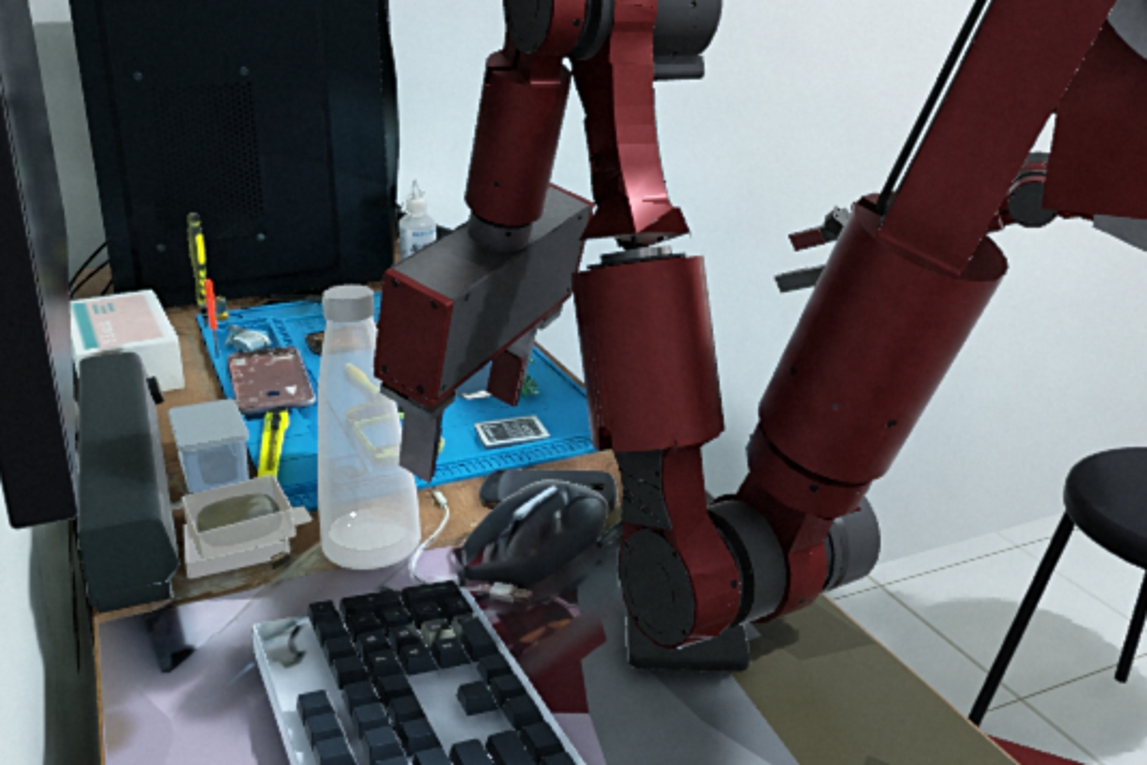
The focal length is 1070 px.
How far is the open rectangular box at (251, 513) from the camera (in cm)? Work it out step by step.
Real size ≈ 6.9 cm
Endpoints: (189, 529), (289, 504)
Size in the image = √((289 − 189)² + (529 − 504)²) = 103 px
Distance from the camera = focal length × real size ÷ size in the image = 1070 × 6.9 ÷ 103 = 71.7 cm
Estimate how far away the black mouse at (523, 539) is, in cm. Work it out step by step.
Real size ≈ 10.8 cm
Endpoints: (471, 579), (591, 489)
Size in the image = √((591 − 471)² + (579 − 489)²) = 150 px
Distance from the camera = focal length × real size ÷ size in the image = 1070 × 10.8 ÷ 150 = 77.0 cm
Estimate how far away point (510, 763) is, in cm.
51.7
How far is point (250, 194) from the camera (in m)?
1.182
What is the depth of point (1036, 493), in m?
2.353
